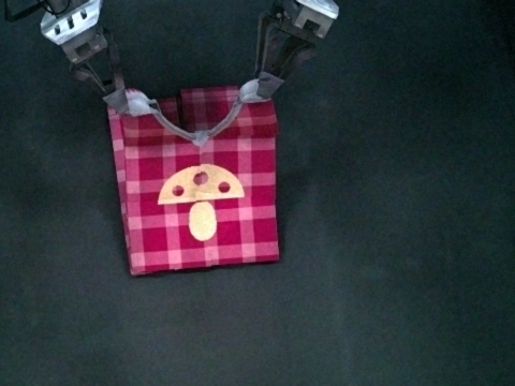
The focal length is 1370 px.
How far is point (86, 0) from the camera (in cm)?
134.3
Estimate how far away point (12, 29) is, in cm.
162.4
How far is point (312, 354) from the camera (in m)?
1.458
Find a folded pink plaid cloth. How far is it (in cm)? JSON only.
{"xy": [177, 189], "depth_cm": 148.8}
